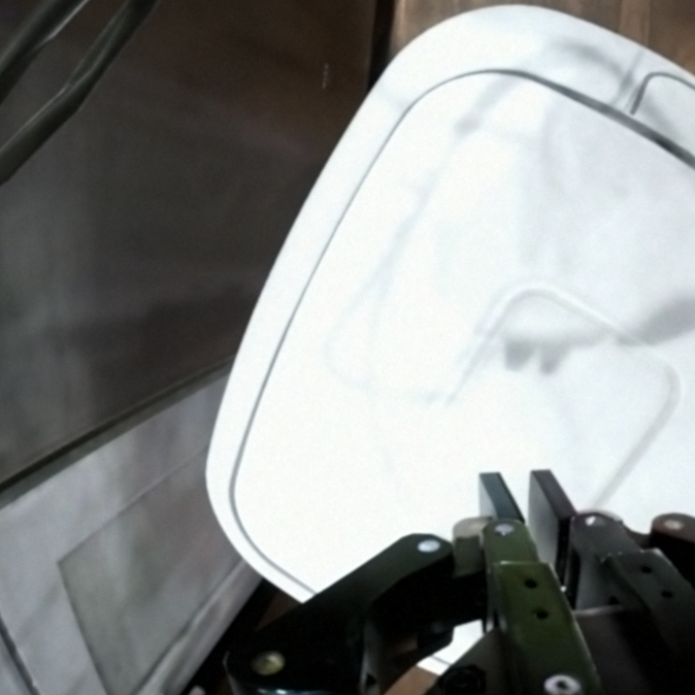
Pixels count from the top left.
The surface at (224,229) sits 0.440 metres from the camera.
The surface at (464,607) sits 0.106 metres from the camera.
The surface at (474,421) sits 0.243 metres from the camera.
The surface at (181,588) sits 0.458 metres from the camera.
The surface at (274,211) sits 0.522 metres from the camera.
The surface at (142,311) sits 0.356 metres from the camera.
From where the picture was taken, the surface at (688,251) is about 0.192 metres away.
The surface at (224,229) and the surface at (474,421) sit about 0.292 metres from each other.
